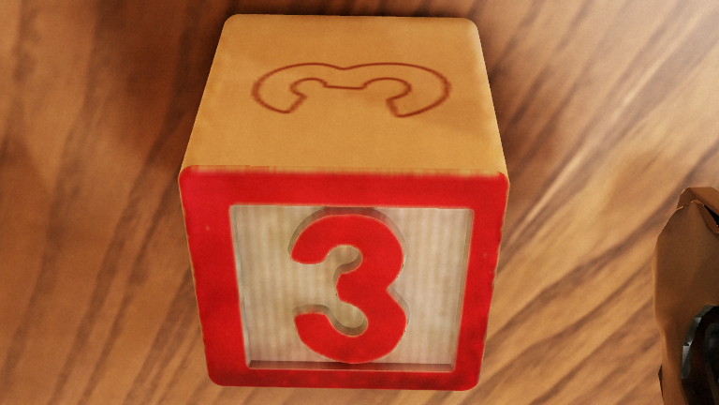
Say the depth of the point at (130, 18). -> 9.7 cm
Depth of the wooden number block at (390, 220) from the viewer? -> 7.7 cm
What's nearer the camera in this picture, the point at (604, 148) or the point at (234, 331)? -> the point at (234, 331)
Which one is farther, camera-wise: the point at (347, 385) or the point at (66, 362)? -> the point at (66, 362)
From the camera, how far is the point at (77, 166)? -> 11.1 cm
